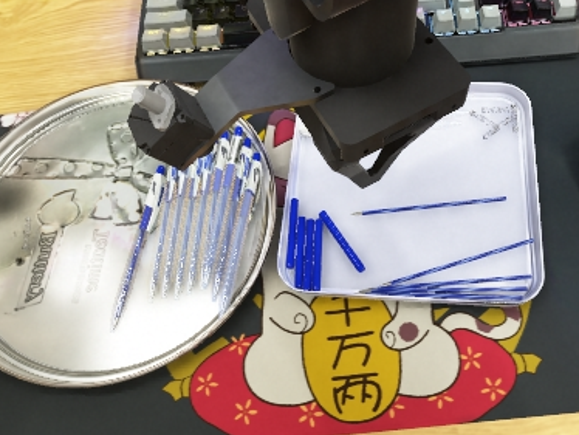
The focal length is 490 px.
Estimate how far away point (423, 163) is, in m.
0.382
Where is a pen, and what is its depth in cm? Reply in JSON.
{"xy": [208, 262], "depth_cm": 34.6}
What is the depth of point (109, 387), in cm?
33.8
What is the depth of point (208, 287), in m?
0.357
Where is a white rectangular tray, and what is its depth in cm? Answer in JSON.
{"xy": [500, 164], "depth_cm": 37.6}
